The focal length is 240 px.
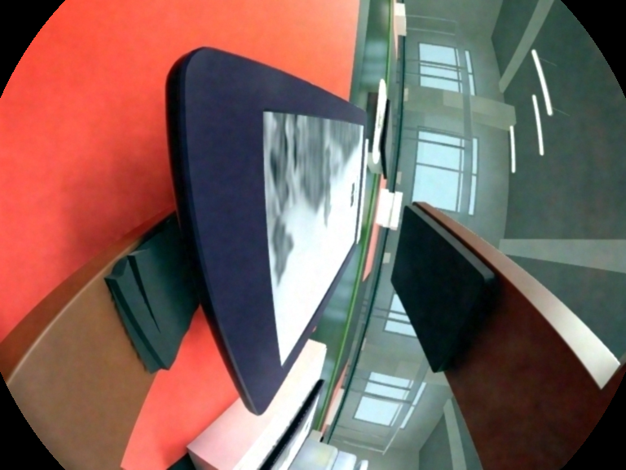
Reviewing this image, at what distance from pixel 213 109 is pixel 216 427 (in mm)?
168

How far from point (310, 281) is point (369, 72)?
0.449 m

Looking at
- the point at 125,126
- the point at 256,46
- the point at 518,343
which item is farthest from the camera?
the point at 256,46

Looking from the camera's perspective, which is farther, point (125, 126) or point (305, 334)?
point (305, 334)

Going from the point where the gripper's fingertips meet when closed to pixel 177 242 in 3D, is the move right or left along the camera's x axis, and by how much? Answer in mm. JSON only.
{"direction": "left", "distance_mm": 28}

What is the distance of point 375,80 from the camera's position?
0.445 m

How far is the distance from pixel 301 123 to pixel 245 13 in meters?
0.082

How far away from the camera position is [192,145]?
0.031 meters

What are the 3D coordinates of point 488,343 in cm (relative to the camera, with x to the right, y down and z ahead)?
(2.9, 1.8, 2.8)

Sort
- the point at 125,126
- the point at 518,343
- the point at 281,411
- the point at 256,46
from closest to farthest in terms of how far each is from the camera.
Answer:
the point at 518,343 < the point at 125,126 < the point at 256,46 < the point at 281,411

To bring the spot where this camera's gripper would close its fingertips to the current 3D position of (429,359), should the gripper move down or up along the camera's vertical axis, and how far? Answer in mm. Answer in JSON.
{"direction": "down", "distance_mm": 24}

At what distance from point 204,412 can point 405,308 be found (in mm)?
134

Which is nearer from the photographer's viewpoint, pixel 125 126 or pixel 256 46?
pixel 125 126

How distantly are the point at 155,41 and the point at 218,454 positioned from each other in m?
0.196

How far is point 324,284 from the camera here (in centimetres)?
12.7

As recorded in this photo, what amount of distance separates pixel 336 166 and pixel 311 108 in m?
0.042

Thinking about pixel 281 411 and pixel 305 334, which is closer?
pixel 305 334

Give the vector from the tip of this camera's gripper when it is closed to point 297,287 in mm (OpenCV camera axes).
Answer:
(-2, 17, 24)

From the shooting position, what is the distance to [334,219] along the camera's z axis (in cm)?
12.1

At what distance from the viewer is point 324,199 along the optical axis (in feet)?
0.324

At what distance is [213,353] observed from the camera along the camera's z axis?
0.110 m

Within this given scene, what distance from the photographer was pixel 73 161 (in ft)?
0.123

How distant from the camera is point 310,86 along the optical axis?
63 millimetres

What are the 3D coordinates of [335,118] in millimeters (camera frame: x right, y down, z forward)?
(9, -49, 91)

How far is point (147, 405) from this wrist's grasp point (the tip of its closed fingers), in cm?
10.0

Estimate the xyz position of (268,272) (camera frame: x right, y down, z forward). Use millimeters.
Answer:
(-12, 10, 63)

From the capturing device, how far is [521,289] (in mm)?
24
